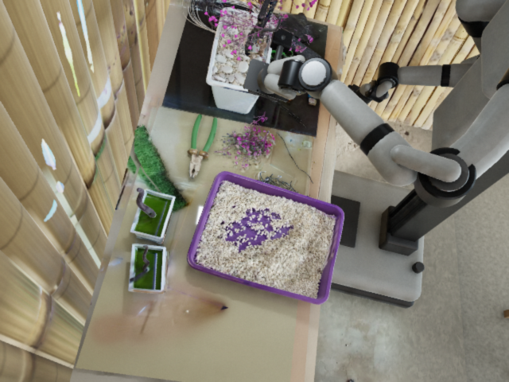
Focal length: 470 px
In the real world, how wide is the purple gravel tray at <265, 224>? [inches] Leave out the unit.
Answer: 12.6
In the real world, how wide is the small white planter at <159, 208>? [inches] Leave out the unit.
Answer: 3.3
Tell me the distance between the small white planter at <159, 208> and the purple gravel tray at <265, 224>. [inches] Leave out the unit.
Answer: 9.8
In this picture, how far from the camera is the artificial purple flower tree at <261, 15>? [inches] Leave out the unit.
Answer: 40.6
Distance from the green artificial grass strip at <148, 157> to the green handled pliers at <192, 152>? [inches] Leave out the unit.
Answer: 4.2
